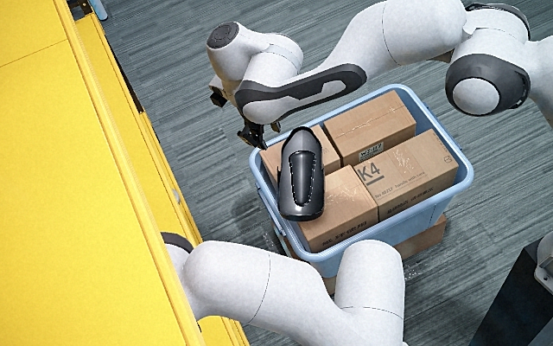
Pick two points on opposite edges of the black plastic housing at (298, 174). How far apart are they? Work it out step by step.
Real size ≈ 14.3 cm
Endpoints: (277, 174), (324, 174)
Size in pixels = 324 − 277 = 47 px
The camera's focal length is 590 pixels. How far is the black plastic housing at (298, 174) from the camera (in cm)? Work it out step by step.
Distance from the camera = focal length × real size / size in pixels = 590 × 14.3 / 47 = 179.5 cm
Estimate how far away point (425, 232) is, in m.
2.060
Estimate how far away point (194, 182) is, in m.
2.486
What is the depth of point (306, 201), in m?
1.767
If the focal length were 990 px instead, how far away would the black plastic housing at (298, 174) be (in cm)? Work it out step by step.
Distance from the camera = focal length × real size / size in pixels = 990 × 14.3 / 47 = 301.2 cm
